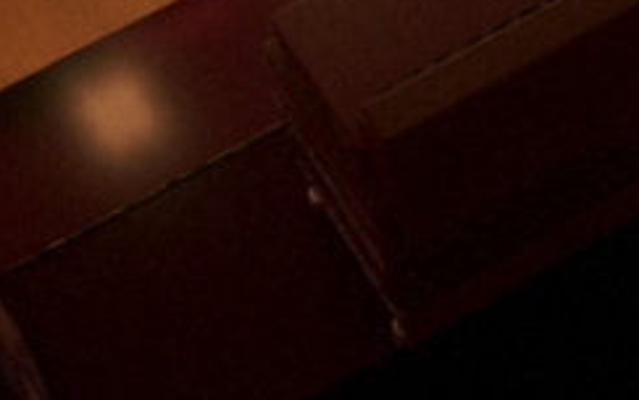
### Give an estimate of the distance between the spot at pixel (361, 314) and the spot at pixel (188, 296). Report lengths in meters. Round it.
roughly 0.14 m

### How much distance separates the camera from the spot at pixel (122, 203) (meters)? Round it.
roughly 0.98 m

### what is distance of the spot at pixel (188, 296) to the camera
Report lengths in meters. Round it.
roughly 0.93 m

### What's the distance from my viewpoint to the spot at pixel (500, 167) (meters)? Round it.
roughly 0.69 m

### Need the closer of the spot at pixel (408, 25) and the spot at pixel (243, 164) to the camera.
the spot at pixel (408, 25)

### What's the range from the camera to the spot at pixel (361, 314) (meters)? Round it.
roughly 0.89 m

